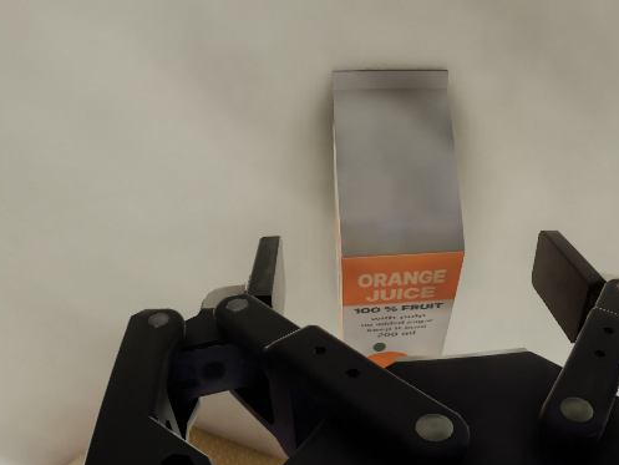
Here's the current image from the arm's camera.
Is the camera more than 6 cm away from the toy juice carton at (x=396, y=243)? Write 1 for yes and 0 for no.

1

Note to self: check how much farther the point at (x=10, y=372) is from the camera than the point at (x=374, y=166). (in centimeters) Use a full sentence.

The additional distance from the camera to the point at (x=10, y=372), beyond the point at (x=374, y=166), is 11.0 cm.

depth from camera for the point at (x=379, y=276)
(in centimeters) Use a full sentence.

In camera coordinates, the point at (x=379, y=276) has a depth of 14.6 cm.

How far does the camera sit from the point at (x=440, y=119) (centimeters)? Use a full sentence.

The estimated depth of the point at (x=440, y=119) from the camera is 14.7 cm.

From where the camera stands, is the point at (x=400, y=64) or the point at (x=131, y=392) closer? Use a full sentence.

Between the point at (x=131, y=392) and the point at (x=400, y=64), the nearer to the camera turns out to be the point at (x=131, y=392).

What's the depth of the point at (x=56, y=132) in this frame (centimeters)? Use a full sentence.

The scene depth at the point at (x=56, y=132) is 15.8 cm.

